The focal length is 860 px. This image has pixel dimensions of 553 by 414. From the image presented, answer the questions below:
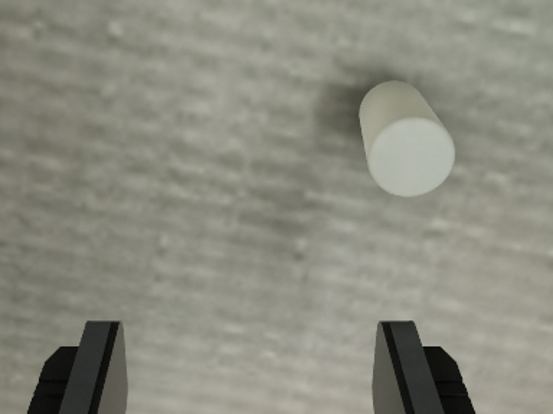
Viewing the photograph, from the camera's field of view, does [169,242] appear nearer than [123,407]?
No

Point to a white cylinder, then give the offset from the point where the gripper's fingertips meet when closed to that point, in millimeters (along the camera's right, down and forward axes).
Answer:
(392, 145), offset (31, -46, 14)

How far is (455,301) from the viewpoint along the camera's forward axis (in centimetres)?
24.4

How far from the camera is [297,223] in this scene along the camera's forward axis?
0.23 meters

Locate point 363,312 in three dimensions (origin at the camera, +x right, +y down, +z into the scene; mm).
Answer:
(25, 30, 245)

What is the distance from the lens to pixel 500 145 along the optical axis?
0.731ft

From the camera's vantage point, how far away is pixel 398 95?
20.2 centimetres

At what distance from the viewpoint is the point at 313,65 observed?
211 mm

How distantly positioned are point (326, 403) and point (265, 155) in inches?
3.29

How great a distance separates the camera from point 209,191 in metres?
0.23

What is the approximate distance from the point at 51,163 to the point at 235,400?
9.1cm

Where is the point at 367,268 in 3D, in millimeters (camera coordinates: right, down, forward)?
(25, 17, 238)

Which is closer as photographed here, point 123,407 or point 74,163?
point 123,407

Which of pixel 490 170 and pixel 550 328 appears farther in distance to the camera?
pixel 550 328

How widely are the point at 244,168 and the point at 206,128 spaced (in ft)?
0.05

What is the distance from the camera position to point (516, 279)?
24.2 centimetres

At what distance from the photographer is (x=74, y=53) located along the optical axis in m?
0.21

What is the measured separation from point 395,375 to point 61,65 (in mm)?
111
